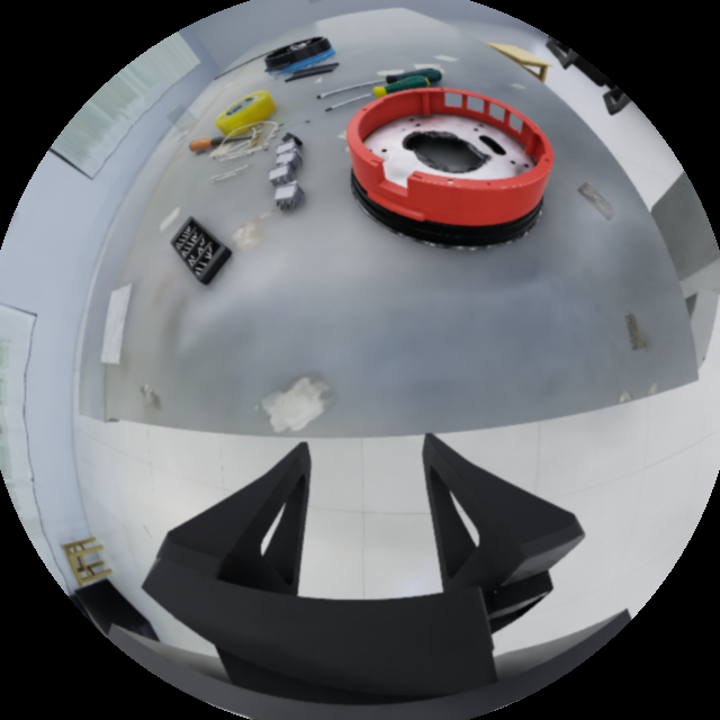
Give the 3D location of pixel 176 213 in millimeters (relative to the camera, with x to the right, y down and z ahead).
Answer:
(-350, -279, 350)

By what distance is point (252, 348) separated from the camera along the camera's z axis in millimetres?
257

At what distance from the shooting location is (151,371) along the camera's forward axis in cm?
29.5

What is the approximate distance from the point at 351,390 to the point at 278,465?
5.72 inches

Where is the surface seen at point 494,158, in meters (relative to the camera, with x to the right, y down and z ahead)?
(0.150, -0.225, 0.199)

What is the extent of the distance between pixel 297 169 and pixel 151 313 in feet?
1.028

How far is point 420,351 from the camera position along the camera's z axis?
0.220 metres

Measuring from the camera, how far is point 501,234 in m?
0.203

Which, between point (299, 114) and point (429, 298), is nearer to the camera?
point (429, 298)

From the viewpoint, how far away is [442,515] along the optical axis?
8.5 cm

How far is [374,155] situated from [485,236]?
0.126 meters

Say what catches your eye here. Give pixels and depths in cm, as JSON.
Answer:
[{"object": "black screwdriver bit case", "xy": [200, 254], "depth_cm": 28.1}, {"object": "grey rocker switch", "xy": [295, 194], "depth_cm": 25.9}, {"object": "long green handled screwdriver", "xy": [389, 79], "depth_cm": 28.0}, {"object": "round base plate", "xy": [401, 182], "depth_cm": 21.5}, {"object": "small yellow green screwdriver", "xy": [411, 83], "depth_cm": 26.1}, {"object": "yellow tape roll", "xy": [254, 108], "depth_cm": 31.4}]

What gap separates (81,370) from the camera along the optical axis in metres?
0.382

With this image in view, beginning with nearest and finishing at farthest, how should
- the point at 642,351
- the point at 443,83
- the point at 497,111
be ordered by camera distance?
the point at 642,351 → the point at 497,111 → the point at 443,83

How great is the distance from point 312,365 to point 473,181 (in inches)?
8.39

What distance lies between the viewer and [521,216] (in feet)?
0.610

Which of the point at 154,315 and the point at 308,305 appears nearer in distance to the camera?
the point at 308,305

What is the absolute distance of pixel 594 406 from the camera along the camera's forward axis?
17.5 centimetres
